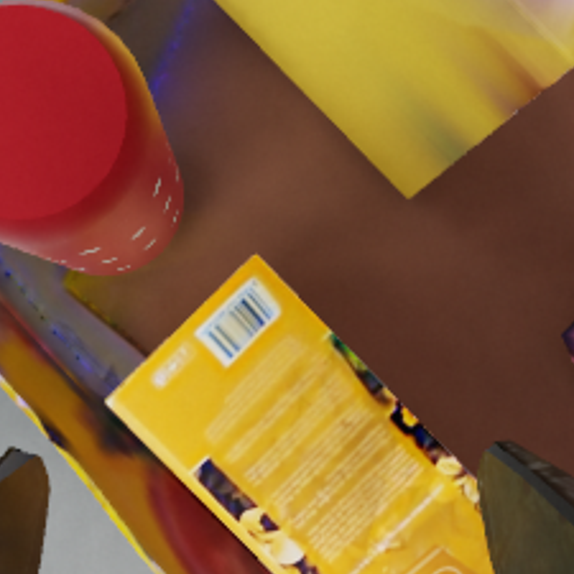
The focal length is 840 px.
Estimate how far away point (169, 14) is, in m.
0.32
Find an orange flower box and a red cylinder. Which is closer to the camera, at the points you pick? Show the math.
Orange flower box: at (381, 570), depth: about 24.5 cm
Red cylinder: at (11, 77), depth: about 18.9 cm
Compare the depths: 18.9 < 24.5
Answer: red cylinder
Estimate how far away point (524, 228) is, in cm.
32.4
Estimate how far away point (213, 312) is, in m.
0.24
